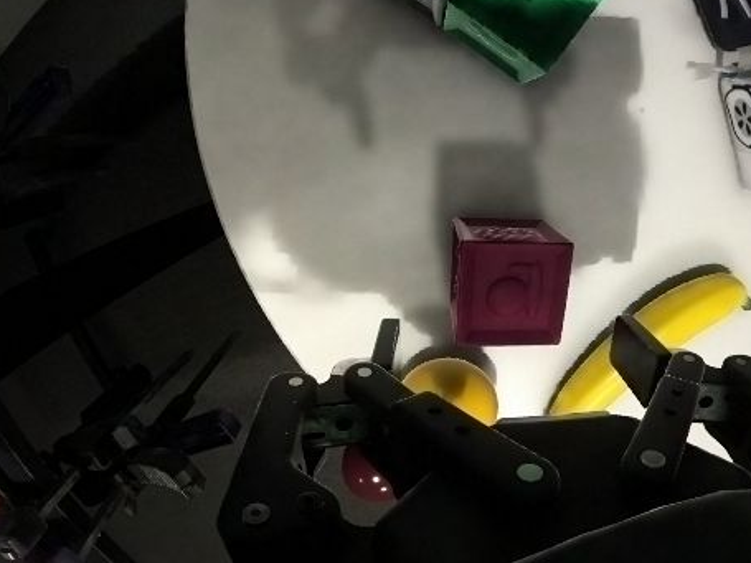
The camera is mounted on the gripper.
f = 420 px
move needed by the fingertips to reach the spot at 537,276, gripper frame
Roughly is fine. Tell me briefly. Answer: Roughly 2 centimetres right, 1 centimetre up and 3 centimetres forward.
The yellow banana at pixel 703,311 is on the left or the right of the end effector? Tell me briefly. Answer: right
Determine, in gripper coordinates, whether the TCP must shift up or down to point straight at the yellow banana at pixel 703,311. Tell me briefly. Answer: It's down.
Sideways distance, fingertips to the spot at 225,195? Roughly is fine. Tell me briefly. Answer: My estimate is 16 centimetres left.
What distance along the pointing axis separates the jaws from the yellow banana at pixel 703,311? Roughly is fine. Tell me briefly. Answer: Approx. 4 centimetres.
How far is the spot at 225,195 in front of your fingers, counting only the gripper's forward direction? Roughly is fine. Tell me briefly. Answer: 8 centimetres more.
